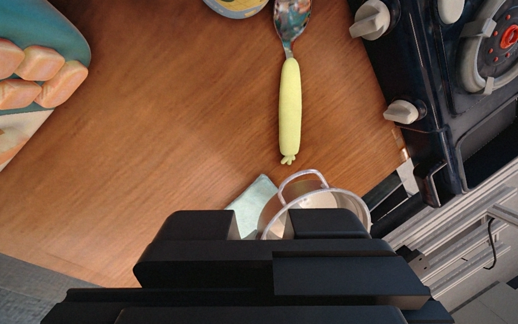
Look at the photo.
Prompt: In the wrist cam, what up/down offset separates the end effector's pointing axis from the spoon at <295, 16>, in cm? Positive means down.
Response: -16.8

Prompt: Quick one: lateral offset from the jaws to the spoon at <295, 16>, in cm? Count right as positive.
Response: 2.7

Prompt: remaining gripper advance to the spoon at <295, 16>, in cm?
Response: 7.0

